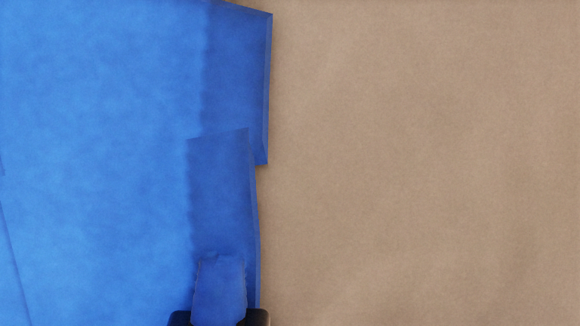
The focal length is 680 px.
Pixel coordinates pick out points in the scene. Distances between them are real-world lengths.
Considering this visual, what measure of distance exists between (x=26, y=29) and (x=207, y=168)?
0.162 ft

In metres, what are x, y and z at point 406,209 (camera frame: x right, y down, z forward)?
(0.028, 0.011, 0.163)

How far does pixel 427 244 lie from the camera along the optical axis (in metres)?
0.165

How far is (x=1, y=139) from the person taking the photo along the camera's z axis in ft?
0.503

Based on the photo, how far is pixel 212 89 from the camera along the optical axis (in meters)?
0.151

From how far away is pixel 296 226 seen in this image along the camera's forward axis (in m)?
0.164

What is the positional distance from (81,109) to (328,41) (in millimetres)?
58

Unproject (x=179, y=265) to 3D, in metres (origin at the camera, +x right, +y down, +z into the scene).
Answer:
(-0.026, 0.024, 0.159)

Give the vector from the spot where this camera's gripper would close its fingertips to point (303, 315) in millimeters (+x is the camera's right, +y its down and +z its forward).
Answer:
(20, -6, 9)

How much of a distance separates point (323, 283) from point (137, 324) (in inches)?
1.81

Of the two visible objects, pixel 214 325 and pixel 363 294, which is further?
pixel 363 294

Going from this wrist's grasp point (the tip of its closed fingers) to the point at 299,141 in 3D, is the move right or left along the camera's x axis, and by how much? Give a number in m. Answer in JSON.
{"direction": "right", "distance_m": 0.019}

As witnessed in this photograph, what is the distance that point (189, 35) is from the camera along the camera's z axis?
0.148 metres

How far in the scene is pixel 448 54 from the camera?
0.506 feet

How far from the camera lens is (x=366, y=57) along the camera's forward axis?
0.506 feet

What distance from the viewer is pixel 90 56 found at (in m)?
0.149

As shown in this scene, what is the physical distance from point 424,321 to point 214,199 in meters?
0.062

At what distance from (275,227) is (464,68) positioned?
0.189 feet

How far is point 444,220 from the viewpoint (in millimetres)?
164

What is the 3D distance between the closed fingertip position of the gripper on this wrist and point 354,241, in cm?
4.1

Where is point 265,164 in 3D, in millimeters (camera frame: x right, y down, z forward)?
(-6, 0, 160)

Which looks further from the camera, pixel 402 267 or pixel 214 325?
pixel 402 267

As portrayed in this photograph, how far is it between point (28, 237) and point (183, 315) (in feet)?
0.135
